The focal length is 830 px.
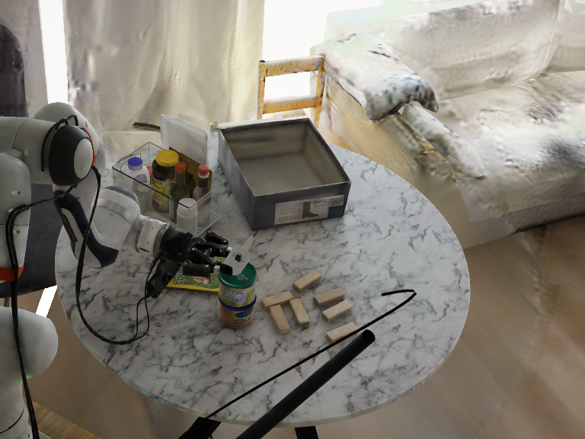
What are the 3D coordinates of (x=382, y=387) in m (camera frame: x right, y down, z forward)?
(0.196, 0.368, 1.818)

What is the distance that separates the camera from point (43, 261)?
2.402 meters

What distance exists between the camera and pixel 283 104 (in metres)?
3.255

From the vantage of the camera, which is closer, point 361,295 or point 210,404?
point 210,404

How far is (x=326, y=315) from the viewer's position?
1.940 metres

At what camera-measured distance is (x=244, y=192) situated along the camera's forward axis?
2157 millimetres

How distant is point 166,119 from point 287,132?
406 mm

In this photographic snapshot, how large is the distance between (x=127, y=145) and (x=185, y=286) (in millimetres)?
1513

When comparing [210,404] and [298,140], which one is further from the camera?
[298,140]

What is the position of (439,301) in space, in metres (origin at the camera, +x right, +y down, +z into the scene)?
(0.362, 0.201, 2.039)

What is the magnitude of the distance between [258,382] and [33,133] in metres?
0.736

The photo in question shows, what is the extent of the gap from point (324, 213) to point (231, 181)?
10.70 inches

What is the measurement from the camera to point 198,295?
196.6cm

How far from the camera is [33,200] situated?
2.572m

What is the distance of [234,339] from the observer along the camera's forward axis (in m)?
1.875

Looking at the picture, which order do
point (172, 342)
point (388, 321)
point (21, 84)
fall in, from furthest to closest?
1. point (21, 84)
2. point (388, 321)
3. point (172, 342)

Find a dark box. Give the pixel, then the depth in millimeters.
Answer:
(267, 171), 2353 millimeters

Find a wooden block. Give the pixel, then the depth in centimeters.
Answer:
[294, 305], 195.4 centimeters

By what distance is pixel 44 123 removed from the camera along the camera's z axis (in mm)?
1403

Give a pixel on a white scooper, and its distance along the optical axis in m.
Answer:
(238, 268), 1.796 m
